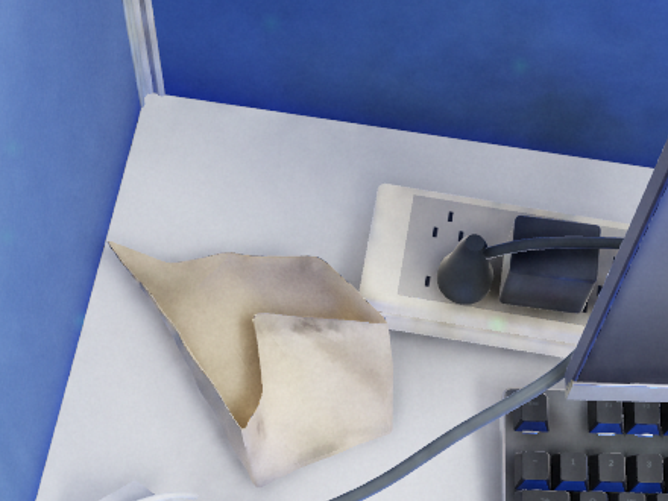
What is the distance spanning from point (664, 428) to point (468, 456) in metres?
0.10

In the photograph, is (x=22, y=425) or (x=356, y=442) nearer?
(x=22, y=425)

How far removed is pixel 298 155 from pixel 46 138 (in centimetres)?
20.9

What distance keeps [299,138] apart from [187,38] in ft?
0.30

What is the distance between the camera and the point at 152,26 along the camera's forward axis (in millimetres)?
732

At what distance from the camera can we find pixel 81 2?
0.62 metres

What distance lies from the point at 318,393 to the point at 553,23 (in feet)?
0.75

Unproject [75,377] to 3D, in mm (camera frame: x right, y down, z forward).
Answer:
(-138, 68, 705)

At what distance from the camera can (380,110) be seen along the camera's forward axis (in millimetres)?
771

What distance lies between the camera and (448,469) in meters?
0.69

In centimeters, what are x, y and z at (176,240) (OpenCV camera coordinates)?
(-8.8, -0.6, 74.6)

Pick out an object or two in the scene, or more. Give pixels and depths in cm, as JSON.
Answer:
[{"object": "beige folded sheet", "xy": [292, 336], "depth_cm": 68.8}]

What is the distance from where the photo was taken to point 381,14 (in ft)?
2.28

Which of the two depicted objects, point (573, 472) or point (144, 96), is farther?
point (144, 96)

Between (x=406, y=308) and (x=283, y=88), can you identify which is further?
(x=283, y=88)

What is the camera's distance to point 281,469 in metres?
0.68

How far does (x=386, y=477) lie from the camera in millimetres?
575

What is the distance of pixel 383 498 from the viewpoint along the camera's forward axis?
26.69 inches
